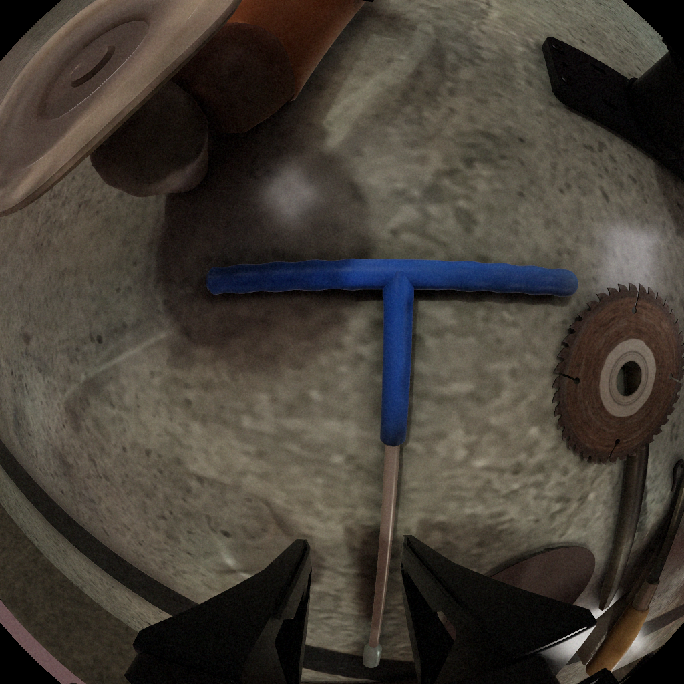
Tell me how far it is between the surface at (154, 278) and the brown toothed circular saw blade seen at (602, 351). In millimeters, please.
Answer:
245 mm
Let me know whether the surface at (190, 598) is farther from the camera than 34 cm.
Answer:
nope
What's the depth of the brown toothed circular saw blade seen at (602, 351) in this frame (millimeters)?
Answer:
117 mm
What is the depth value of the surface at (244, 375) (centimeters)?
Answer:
14.4 cm
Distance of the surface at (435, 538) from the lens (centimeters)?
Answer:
14.1 cm
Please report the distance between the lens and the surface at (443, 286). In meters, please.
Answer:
0.122 m
